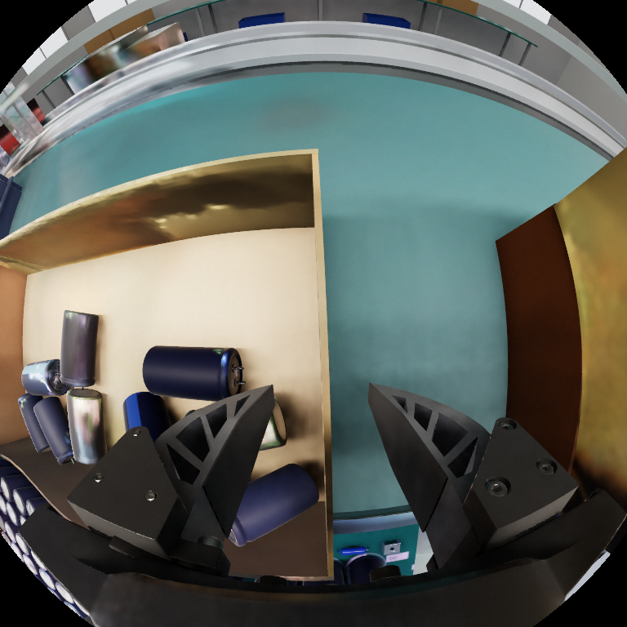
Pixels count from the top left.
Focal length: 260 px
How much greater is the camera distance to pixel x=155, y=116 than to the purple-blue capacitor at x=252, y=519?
109 millimetres.
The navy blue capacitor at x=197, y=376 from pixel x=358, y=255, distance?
139 millimetres.
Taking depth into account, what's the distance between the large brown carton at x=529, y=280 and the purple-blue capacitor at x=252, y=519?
244 millimetres.
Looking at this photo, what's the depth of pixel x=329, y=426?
95 millimetres.
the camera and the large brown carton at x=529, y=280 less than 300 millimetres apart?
Yes.
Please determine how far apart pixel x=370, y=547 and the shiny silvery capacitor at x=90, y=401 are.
270 millimetres.
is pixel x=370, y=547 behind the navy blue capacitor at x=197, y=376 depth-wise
Yes.
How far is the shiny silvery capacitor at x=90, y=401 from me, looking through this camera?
151 millimetres.
